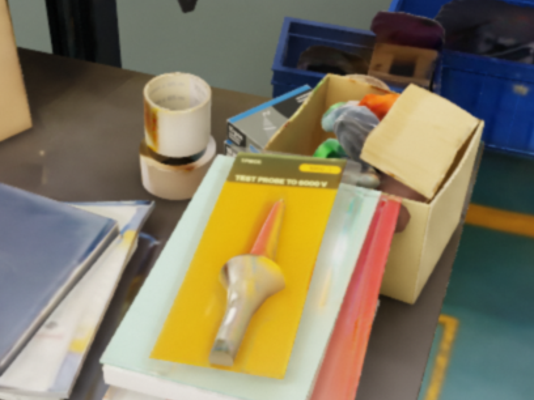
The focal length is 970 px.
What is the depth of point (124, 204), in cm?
120.1
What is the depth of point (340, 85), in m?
1.196
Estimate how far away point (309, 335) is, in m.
0.897
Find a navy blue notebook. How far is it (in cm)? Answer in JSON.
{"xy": [0, 311], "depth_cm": 105.2}
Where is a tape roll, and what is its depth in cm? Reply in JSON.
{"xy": [179, 122], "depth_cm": 121.1}
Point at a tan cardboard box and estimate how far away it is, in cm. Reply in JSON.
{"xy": [423, 140], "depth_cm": 109.7}
